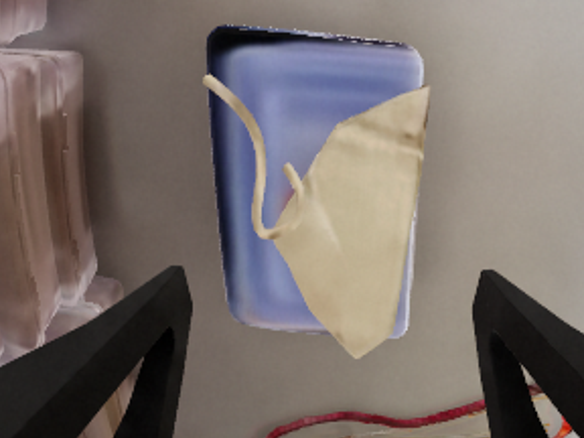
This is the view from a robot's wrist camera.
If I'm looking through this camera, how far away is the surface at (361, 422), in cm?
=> ~23.8 cm
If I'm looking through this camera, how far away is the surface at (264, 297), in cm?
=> ~17.1 cm
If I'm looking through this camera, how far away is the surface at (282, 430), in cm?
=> ~24.3 cm
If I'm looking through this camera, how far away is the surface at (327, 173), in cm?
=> ~14.5 cm
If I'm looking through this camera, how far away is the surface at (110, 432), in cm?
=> ~20.9 cm
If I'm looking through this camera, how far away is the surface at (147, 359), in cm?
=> ~10.2 cm
